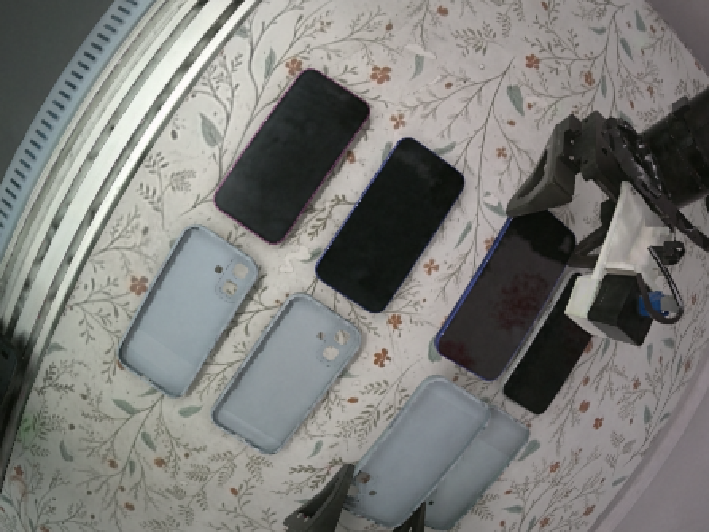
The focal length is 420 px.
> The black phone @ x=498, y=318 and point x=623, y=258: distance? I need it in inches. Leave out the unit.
5.0
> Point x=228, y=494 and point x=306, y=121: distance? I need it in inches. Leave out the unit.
14.4
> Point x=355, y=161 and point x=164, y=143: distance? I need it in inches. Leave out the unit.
6.7
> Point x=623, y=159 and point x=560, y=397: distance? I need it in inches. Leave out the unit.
12.3
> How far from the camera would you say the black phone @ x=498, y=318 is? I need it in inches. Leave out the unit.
12.6
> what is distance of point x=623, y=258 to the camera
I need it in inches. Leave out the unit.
8.4
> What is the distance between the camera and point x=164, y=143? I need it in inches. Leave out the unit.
12.8
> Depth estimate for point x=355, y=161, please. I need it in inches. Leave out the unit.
13.8
